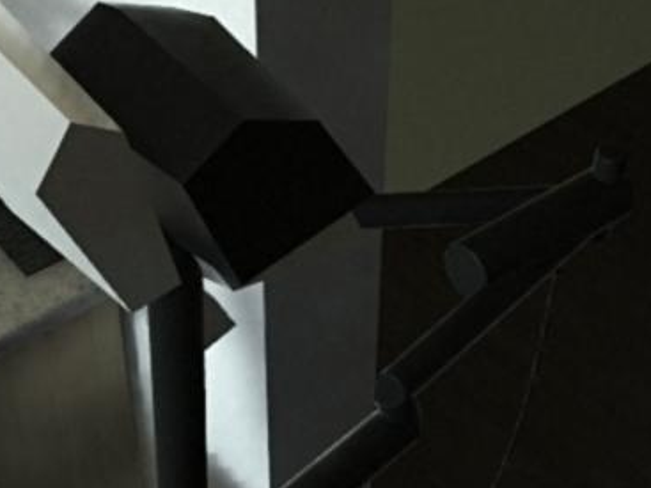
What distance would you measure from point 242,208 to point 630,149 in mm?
2283

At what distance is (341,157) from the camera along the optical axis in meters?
0.59

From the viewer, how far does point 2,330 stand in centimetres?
130.4

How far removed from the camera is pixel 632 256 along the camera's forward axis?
101.86 inches

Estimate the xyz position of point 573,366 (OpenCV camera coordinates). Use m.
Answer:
(0.378, 0.187, 2.414)

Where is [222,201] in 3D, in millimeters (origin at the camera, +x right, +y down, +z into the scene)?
(-37, -15, 561)

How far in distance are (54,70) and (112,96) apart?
0.106 ft

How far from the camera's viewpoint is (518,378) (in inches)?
94.28

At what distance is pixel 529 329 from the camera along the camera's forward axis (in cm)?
246.9

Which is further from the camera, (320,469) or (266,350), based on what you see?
(266,350)

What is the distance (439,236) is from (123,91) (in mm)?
2073

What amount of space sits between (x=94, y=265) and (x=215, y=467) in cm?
91.5

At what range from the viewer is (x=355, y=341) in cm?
131.9

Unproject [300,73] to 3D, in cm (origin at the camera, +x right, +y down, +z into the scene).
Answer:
(-1.7, -11.6, 107.6)

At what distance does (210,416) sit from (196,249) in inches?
31.73

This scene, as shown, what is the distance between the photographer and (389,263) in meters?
2.57

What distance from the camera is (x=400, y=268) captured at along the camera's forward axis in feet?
8.41

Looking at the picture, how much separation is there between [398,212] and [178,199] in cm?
41.2

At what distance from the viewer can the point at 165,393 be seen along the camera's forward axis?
2.237 ft
